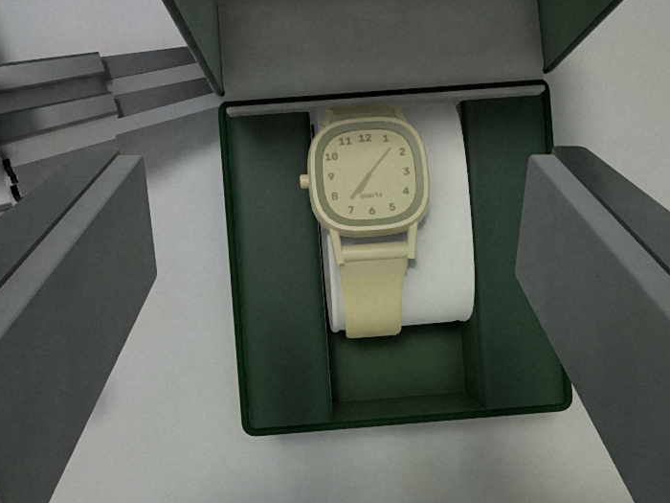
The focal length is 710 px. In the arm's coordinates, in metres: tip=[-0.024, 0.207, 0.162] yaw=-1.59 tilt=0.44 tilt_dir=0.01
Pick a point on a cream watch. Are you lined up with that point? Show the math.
Cream watch: at (368, 152)
Spot straight below the gripper: (338, 233)
Offset right in the image ≈ 0.009 m
Offset up in the image ≈ 0.023 m
Image right, in the arm's axes = (cos(yaw), sin(yaw)) = (cos(-1.59), sin(-1.59)) = (-0.019, -1.000)
Image up, in the arm's axes = (-sin(yaw), cos(yaw)) = (1.000, -0.019)
Move = offset right × image right + offset up × image up = 0.009 × (-0.019, -1.000) + 0.023 × (1.000, -0.019) = (0.023, -0.009) m
Goal = tip + move = (-0.024, 0.207) + (0.023, -0.009) = (-0.001, 0.198) m
Length of the move = √(0.023² + (-0.009)²) = 0.025 m
Lined up (within 0.02 m)? 0.025 ≥ 0.02, so no
